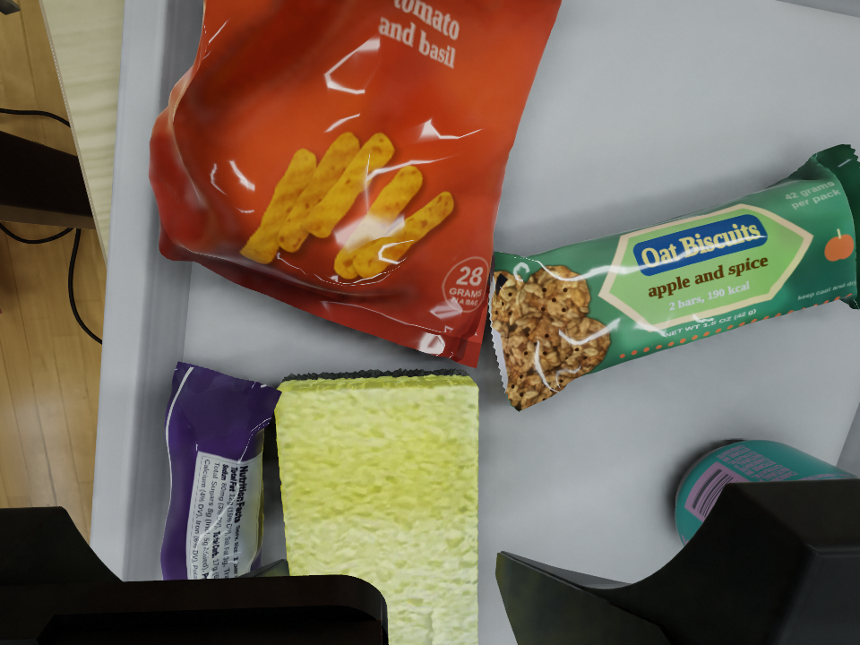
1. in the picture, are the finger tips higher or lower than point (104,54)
The finger tips are lower in the picture.
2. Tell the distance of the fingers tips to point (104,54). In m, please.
Around 0.207 m, I'd say.
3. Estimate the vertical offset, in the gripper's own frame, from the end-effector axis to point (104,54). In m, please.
It's 0.172 m up.
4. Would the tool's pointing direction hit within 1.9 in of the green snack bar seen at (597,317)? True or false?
false
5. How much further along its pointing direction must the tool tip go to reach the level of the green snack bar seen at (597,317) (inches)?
0.5 in along the approach axis.
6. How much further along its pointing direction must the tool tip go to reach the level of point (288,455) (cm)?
0.9 cm forward.
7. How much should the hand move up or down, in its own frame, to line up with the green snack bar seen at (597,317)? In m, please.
Go 0.089 m up.
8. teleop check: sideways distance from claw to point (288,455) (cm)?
Looks like 3.6 cm to the left.
